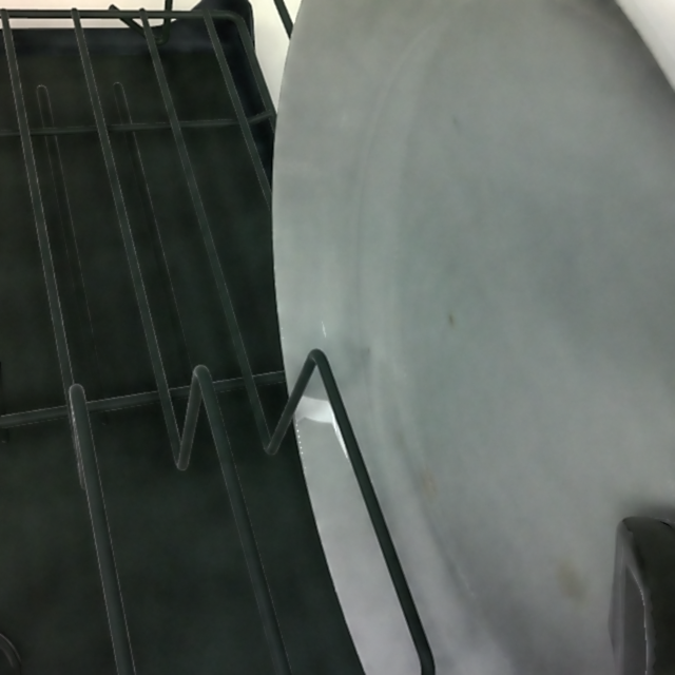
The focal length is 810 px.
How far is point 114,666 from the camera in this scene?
0.776 feet

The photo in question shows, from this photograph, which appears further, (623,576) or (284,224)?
(284,224)

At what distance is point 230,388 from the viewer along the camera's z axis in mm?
269

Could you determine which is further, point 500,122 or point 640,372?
point 500,122

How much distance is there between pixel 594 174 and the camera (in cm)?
11.8

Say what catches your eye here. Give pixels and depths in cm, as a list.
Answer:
- black dish rack (116,617): 15.2 cm

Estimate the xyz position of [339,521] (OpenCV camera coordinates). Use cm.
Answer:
(0.0, 5.3, 23.5)

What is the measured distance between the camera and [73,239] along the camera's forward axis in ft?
1.01

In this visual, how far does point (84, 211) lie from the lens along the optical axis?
318mm

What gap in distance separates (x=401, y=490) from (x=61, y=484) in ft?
0.37

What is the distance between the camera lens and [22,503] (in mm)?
255

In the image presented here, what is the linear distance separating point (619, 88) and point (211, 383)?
10.9 centimetres

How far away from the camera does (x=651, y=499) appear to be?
0.387 feet

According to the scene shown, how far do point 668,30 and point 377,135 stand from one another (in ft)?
0.39

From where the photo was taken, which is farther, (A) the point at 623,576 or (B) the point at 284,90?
(B) the point at 284,90

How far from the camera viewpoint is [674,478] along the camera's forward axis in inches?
4.42

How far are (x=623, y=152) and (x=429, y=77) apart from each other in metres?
0.06

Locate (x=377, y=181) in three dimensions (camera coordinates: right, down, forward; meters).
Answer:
(0.010, -0.038, 0.198)
